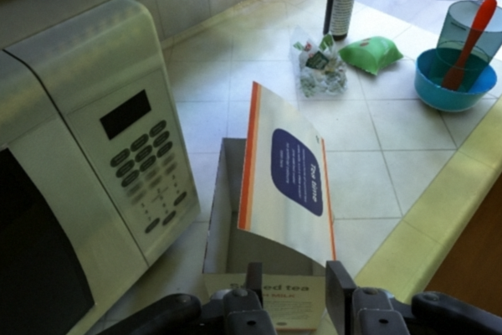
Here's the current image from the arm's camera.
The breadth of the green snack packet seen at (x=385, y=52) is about 8.2 centimetres.
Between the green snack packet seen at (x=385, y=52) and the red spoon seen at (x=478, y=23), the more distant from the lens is the green snack packet.
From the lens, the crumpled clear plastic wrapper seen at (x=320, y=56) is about 56.1 centimetres away.
